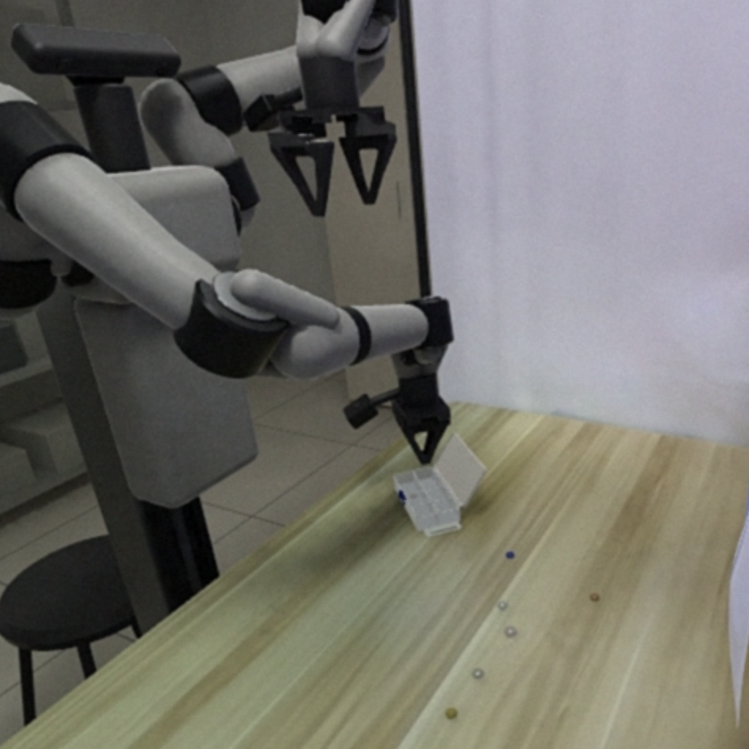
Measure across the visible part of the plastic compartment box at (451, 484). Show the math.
Real size ≈ 12.5 cm
Edges: (409, 515), (480, 463)
Size in pixels = √((480 − 409)² + (515 − 463)²) = 88 px
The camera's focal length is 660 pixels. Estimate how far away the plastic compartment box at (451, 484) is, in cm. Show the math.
Depth = focal length × real size ÷ size in pixels = 660 × 12.5 ÷ 88 = 93.8 cm
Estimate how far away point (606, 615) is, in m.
0.741
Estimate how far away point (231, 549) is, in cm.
215.8
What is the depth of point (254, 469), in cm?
265.8
